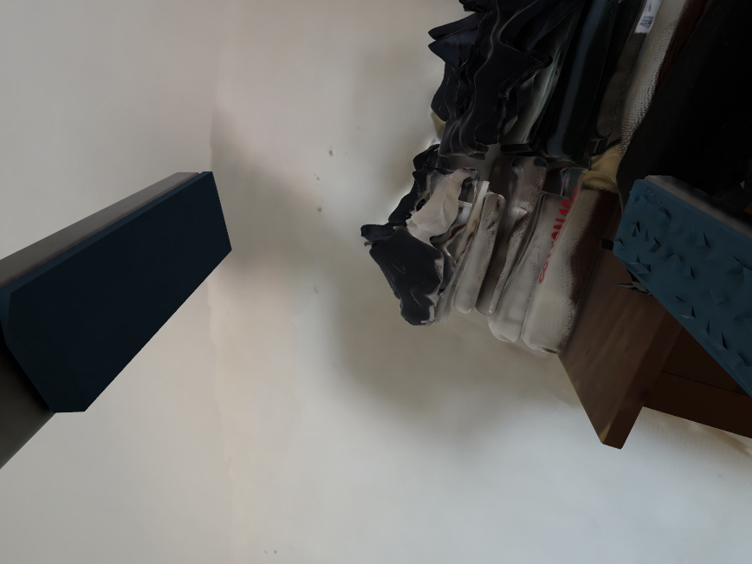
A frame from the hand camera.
- How much should the claw move across and up or down to aim at the spot at 634,288? Round it.
- 8 inches right; 6 inches down.
- Let me know the depth of the spot at 634,288. Round it.
- 13 inches.
- how far till the fingertips are even with the spot at 735,188
Round it.
- 7 inches.
- What lateral offset separates the spot at 735,188 from the gripper's fingertips? Round it.
- 8 inches right.
